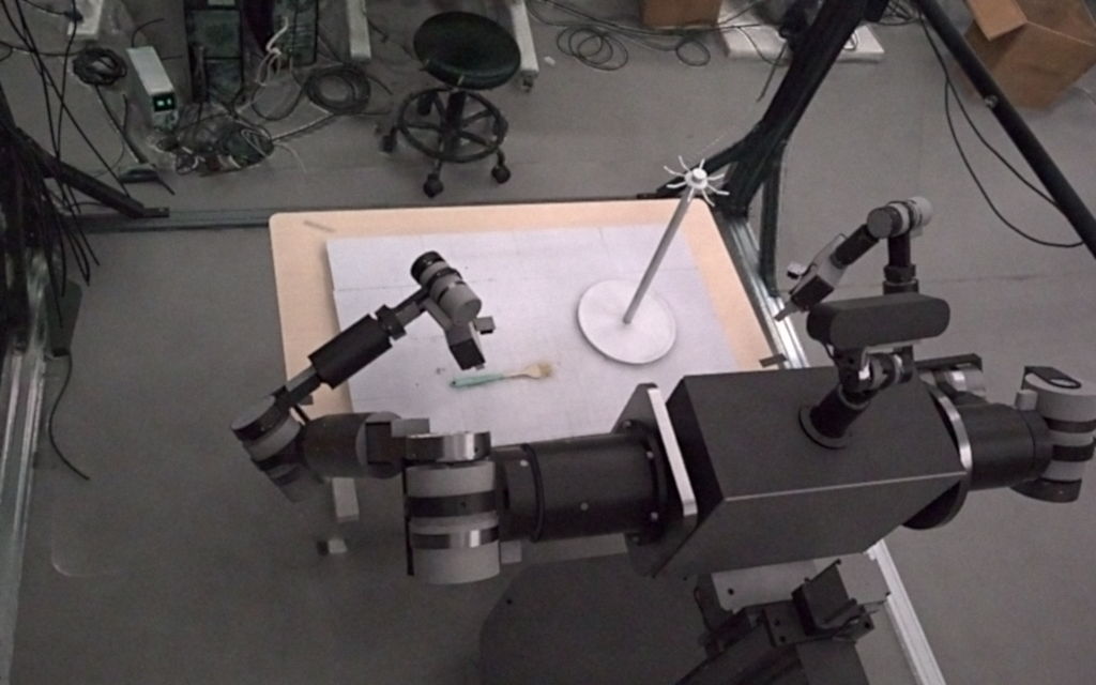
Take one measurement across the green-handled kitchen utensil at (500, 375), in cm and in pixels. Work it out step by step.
Actual size ~ 19.9 cm
Opposite edges: (449, 382), (550, 369)
Apparent size = sqrt((550 - 449)**2 + (382 - 369)**2) = 102 px
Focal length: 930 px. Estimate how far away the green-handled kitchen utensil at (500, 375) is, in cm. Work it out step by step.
Depth = focal length * actual size / apparent size = 930 * 19.9 / 102 = 181.4 cm
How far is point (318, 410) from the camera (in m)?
1.652
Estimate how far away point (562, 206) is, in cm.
207.5
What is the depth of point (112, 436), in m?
2.171
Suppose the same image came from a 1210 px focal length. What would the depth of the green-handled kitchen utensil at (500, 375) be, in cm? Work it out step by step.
Depth = focal length * actual size / apparent size = 1210 * 19.9 / 102 = 236.1 cm
